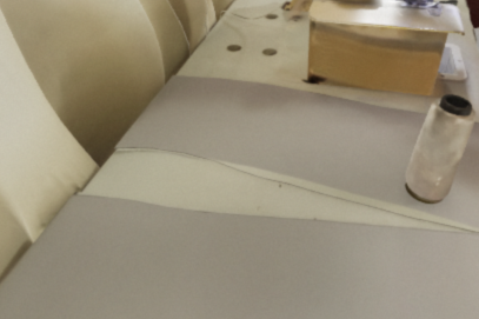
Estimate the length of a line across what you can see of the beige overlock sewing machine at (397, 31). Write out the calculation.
Physical size ~ 21.2 cm
Opposite edges: (309, 31), (464, 31)
Apparent size = 464 - 309 = 155 px
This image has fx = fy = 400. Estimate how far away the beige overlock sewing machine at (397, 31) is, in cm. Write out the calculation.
Depth = focal length * physical size / apparent size = 400 * 21.2 / 155 = 54.7 cm
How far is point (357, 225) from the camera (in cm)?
42.0
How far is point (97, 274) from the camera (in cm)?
36.7
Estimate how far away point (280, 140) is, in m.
0.52
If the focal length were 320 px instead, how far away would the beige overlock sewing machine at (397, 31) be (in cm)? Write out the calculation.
Depth = focal length * physical size / apparent size = 320 * 21.2 / 155 = 43.8 cm
